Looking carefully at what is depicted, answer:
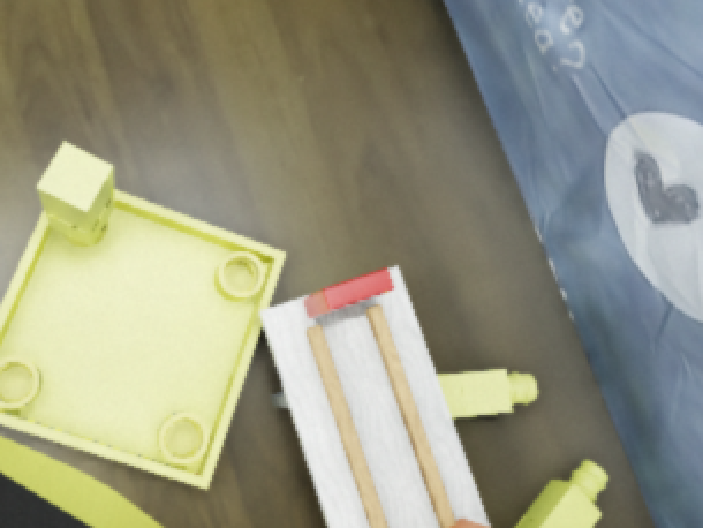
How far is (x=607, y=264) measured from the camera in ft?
1.797

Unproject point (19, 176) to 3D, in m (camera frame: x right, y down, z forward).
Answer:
(-0.231, -0.062, 0.538)

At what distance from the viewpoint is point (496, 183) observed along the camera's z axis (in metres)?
0.645

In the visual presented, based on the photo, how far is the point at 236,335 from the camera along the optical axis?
56.0 centimetres

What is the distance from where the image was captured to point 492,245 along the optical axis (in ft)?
2.082

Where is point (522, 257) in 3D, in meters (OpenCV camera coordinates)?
(0.136, -0.007, 0.641)

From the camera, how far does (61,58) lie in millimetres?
558

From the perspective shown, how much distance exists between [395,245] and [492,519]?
0.211 metres

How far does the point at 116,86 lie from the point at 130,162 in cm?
5.9

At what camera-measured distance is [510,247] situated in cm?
63.9

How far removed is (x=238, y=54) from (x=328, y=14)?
8.4cm

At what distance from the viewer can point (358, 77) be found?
625mm

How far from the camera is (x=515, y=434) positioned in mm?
615
